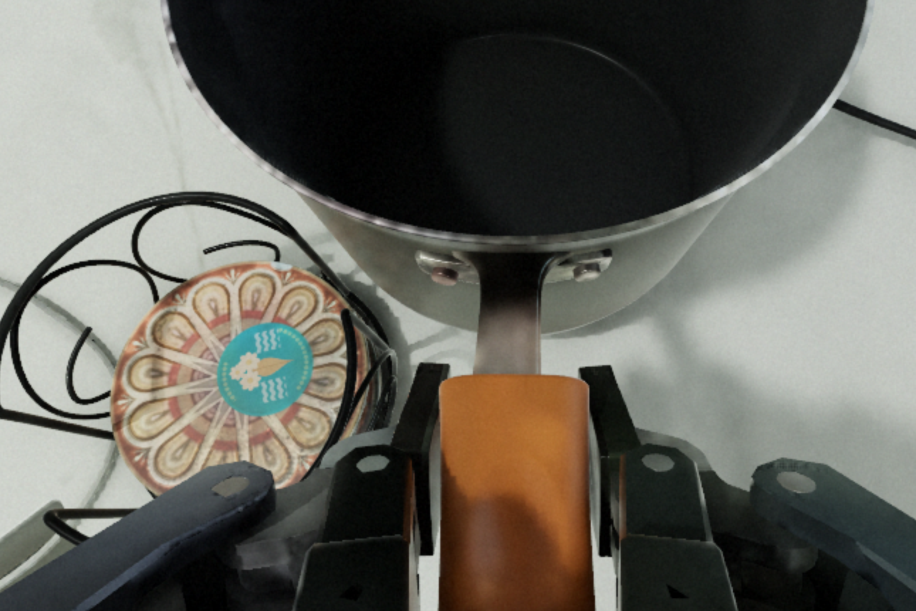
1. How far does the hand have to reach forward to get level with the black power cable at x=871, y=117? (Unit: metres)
About 0.183 m.
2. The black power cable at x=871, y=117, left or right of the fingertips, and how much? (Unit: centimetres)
Right 17.2 cm.
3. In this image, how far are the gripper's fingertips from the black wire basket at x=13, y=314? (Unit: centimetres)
About 17.6 cm.
